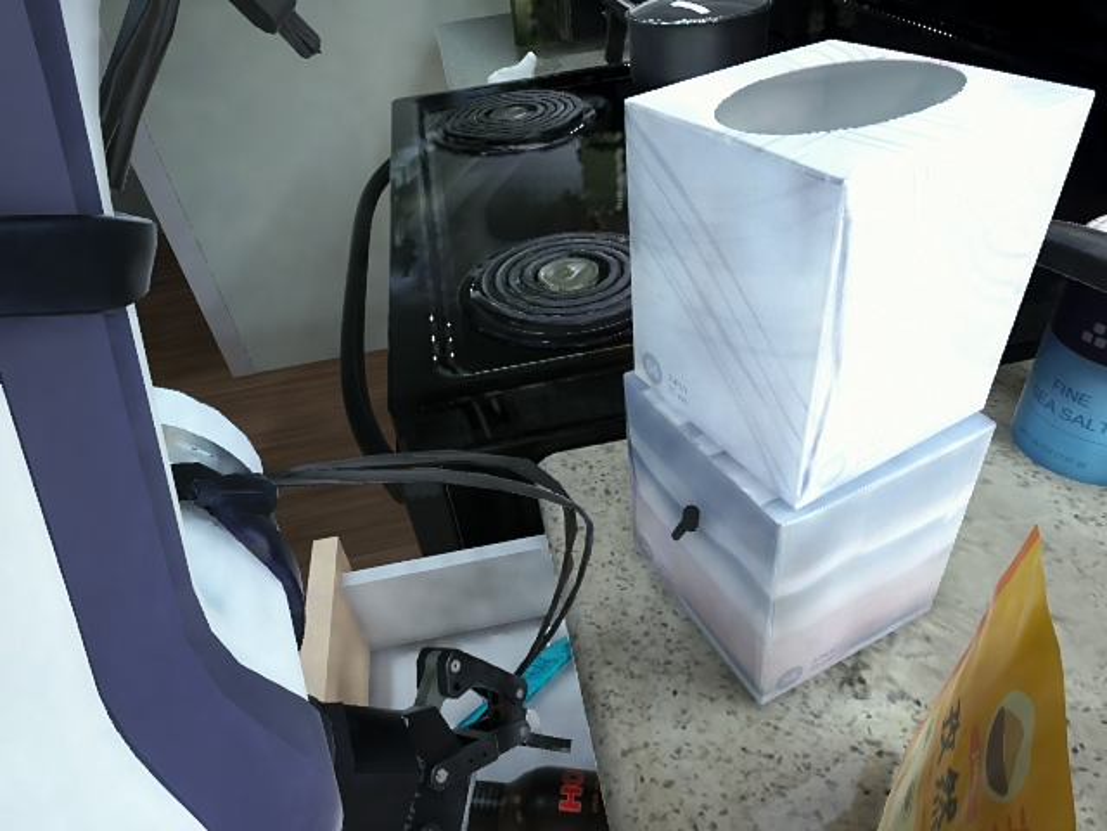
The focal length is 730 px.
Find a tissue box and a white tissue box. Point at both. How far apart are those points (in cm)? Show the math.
Tissue box: at (793, 606), depth ≈ 31.0 cm
White tissue box: at (915, 199), depth ≈ 21.4 cm
Offset across the image ≈ 14.5 cm
Depth offset = 31.0 - 21.4 = 9.6 cm
Straight-line distance = sqrt(offset across the image^2 + depth offset^2) = sqrt(14.5^2 + 9.6^2) = 17.4 cm
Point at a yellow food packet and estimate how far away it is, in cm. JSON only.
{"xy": [1016, 741], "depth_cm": 19.4}
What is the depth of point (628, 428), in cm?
37.7
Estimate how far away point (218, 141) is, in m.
1.819
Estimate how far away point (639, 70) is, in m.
0.928
